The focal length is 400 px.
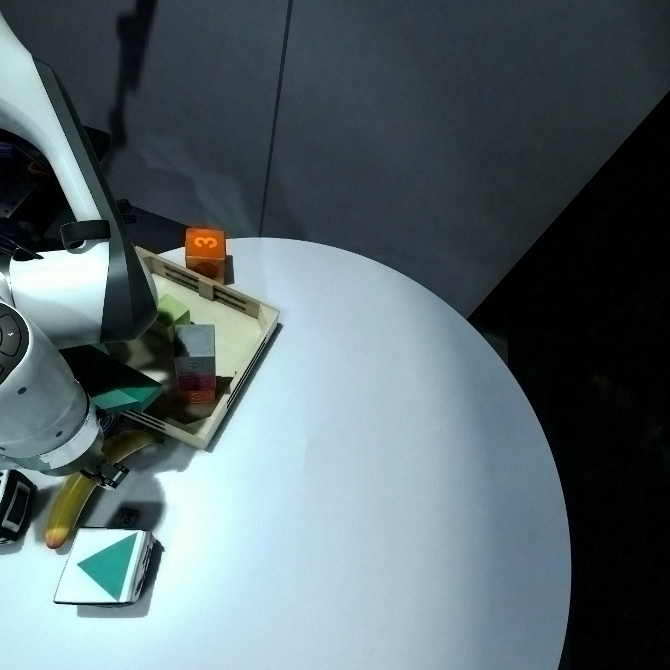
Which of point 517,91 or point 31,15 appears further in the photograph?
point 31,15

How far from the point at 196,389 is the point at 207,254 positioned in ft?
0.890

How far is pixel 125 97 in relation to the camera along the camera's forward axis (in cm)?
146.8

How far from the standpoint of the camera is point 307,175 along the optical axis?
1535 mm

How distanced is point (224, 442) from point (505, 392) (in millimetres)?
585

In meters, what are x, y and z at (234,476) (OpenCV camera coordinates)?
(-0.158, 0.223, 0.629)

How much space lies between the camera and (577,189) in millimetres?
1336

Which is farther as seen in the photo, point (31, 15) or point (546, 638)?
point (31, 15)

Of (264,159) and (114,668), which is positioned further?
(264,159)

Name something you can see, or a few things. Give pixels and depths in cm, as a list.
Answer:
- yellow banana (72, 501): 51.9 cm
- pink block (210, 379): 61.0 cm
- gray block (199, 354): 55.0 cm

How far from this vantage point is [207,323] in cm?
76.5

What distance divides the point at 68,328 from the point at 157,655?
0.421 meters

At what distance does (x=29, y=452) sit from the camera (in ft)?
1.184

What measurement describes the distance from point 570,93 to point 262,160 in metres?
1.021

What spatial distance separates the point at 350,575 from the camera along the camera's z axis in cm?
59.1

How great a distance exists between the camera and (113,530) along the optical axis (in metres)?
0.485

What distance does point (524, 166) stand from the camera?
51.94 inches

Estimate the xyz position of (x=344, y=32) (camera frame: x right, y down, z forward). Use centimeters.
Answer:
(2.8, -86.2, 115.8)
